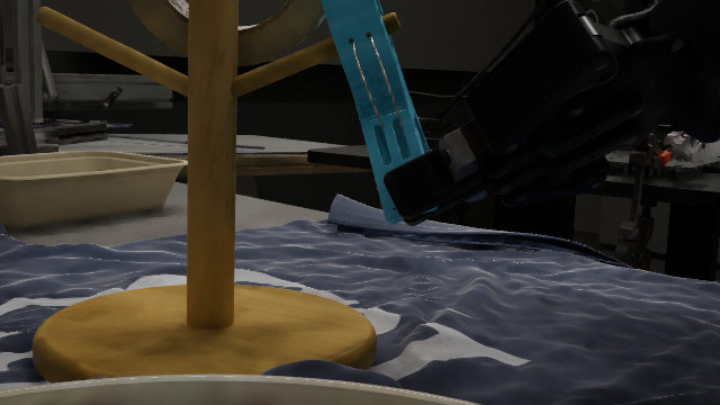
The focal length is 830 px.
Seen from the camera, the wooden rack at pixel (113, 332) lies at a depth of 0.389m.
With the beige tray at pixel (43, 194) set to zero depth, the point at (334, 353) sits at -0.342m.
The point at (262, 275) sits 0.557m from the camera.
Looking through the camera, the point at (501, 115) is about 0.319m away.
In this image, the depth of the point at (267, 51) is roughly 0.417m.
